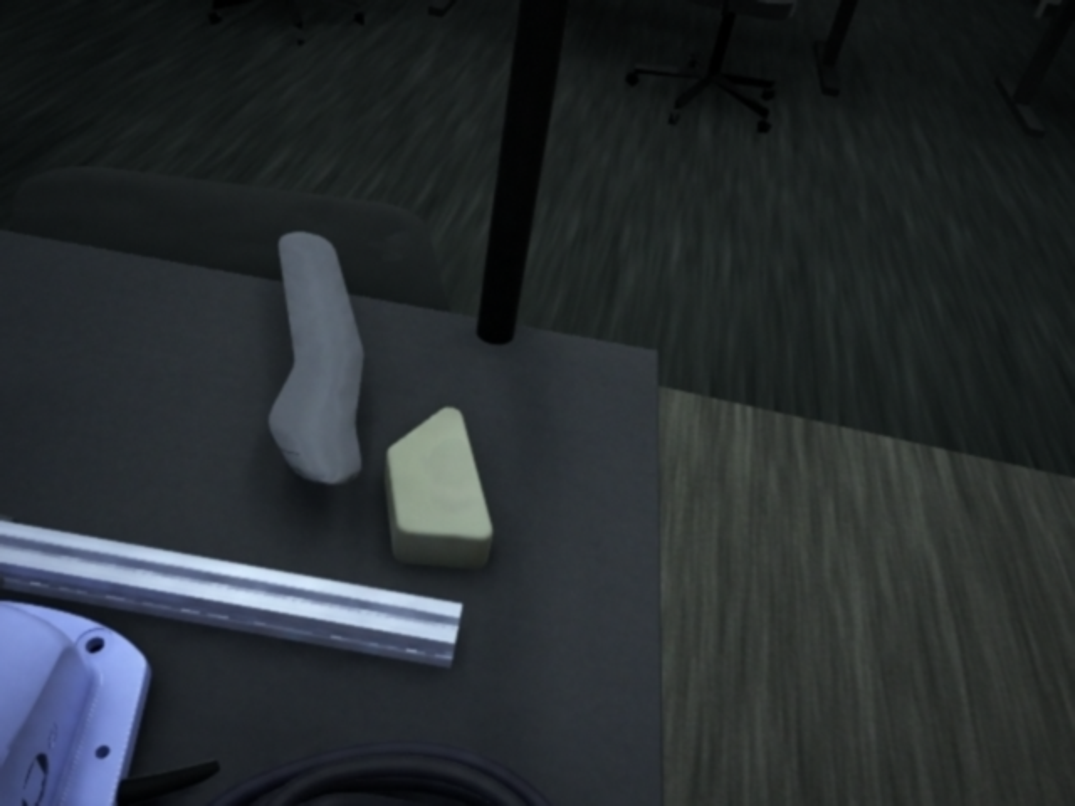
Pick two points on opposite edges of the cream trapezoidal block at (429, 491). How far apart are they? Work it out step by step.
Physical size ~ 5.6 cm
Edges: (386, 497), (480, 486)
Size in the image = sqrt((480 - 386)**2 + (497 - 486)**2) = 95 px
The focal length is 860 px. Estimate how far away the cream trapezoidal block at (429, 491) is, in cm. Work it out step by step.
Depth = focal length * physical size / size in the image = 860 * 5.6 / 95 = 50.7 cm
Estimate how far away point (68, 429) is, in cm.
53.4
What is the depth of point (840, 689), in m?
1.553
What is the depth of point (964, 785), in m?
1.447
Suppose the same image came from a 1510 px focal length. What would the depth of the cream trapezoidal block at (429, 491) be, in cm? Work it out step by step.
Depth = focal length * physical size / size in the image = 1510 * 5.6 / 95 = 89.0 cm
